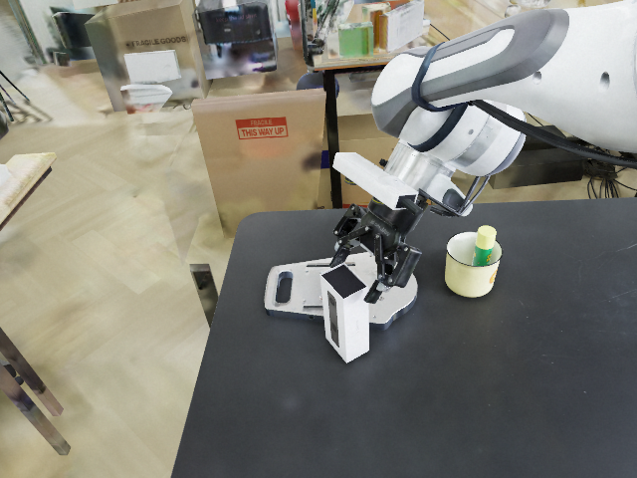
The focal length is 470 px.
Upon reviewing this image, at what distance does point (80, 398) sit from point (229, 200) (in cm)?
96.8

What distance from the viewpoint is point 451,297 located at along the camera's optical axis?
2.875 ft

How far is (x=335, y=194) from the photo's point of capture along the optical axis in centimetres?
210.9

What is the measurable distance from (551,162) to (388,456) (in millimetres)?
2042

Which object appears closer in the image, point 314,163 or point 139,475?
point 139,475

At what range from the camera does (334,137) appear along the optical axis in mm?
1931

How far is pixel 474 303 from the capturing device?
2.826 feet

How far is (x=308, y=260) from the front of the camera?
982 mm

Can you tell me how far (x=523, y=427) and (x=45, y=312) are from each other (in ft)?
6.274

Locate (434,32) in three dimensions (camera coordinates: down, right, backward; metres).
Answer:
(-0.821, 0.460, -1.892)

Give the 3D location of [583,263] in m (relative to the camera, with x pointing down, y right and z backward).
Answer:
(0.046, 0.506, -0.918)

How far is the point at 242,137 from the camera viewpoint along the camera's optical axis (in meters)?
1.899

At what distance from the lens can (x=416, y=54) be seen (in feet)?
1.628

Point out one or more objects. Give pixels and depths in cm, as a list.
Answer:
- yellow cup (468, 285): 84.6 cm

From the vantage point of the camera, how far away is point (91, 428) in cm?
152.6

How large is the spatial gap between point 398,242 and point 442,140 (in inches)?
7.01

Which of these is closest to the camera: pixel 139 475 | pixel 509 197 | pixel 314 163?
pixel 139 475

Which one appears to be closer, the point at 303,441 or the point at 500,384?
the point at 303,441
